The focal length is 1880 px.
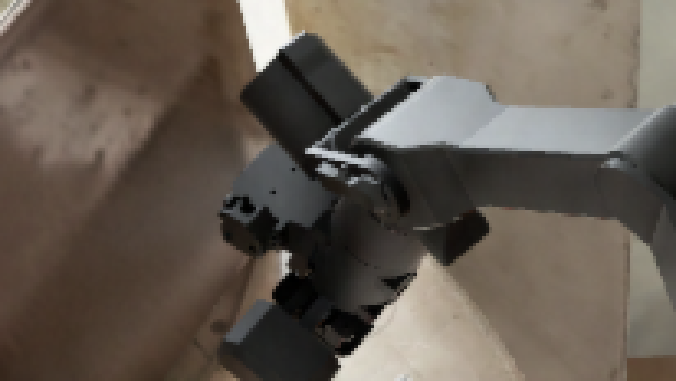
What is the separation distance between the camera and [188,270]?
1184 millimetres

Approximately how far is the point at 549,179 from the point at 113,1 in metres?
0.28

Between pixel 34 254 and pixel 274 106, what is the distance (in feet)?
0.50

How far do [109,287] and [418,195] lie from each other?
0.827 feet

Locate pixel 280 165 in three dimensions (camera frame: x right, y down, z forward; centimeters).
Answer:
(-3.3, -1.4, 108.9)

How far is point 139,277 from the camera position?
1.13 meters

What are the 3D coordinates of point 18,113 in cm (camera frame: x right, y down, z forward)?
(-16.4, -4.0, 96.0)

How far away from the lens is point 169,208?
3.712ft

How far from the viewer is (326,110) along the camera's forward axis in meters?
1.00

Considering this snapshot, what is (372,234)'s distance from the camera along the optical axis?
1004 mm

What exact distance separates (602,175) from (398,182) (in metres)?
0.16

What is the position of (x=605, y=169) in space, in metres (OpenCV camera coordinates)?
(0.112, -0.009, 0.788)

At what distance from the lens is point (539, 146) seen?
2.759 ft

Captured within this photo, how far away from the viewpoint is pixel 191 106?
1114 mm

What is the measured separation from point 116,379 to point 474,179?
0.34 meters

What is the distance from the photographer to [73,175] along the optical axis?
102.6 centimetres

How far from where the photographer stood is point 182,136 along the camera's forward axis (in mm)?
1116
